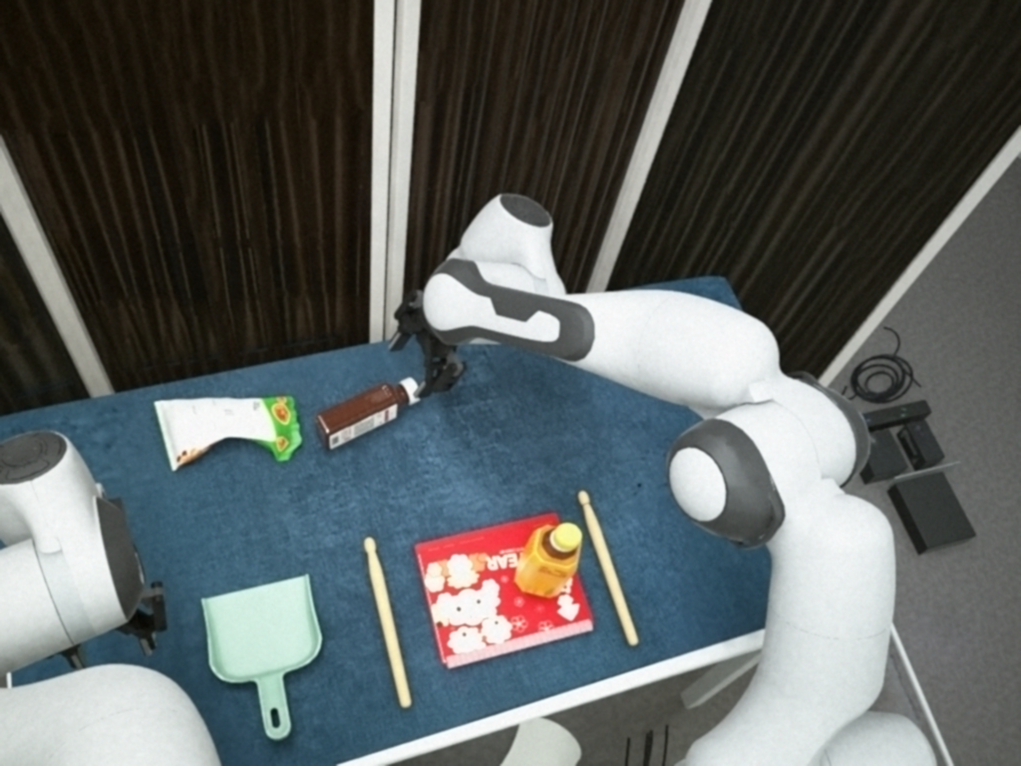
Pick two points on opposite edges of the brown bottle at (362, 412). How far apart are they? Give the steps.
True span: about 14.6 cm
Edges: (317, 435), (406, 391)
Span in the image = sqrt((406 - 317)^2 + (435 - 391)^2) = 99 px
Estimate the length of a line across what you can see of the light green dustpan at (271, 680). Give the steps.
True span: about 21.1 cm
Edges: (252, 588), (284, 737)
Span in the image = sqrt((284 - 252)^2 + (737 - 588)^2) = 152 px
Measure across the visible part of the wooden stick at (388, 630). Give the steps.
True span: about 23.6 cm
Edges: (368, 537), (405, 707)
Span in the image = sqrt((405 - 368)^2 + (707 - 537)^2) = 174 px
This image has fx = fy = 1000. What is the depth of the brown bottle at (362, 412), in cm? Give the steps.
Depth = focal length * true span / span in the image = 1000 * 14.6 / 99 = 147.5 cm
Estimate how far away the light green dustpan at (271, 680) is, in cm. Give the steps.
Depth = focal length * true span / span in the image = 1000 * 21.1 / 152 = 138.8 cm
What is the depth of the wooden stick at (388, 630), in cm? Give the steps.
Depth = focal length * true span / span in the image = 1000 * 23.6 / 174 = 135.6 cm
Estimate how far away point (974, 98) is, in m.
1.476
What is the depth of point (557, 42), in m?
1.392
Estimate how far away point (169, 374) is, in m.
1.829
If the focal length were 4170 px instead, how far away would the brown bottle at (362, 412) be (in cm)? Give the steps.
Depth = focal length * true span / span in the image = 4170 * 14.6 / 99 = 615.0 cm
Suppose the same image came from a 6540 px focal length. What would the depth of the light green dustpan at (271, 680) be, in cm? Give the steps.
Depth = focal length * true span / span in the image = 6540 * 21.1 / 152 = 907.9 cm
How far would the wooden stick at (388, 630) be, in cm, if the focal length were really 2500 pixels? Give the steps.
Depth = focal length * true span / span in the image = 2500 * 23.6 / 174 = 339.1 cm
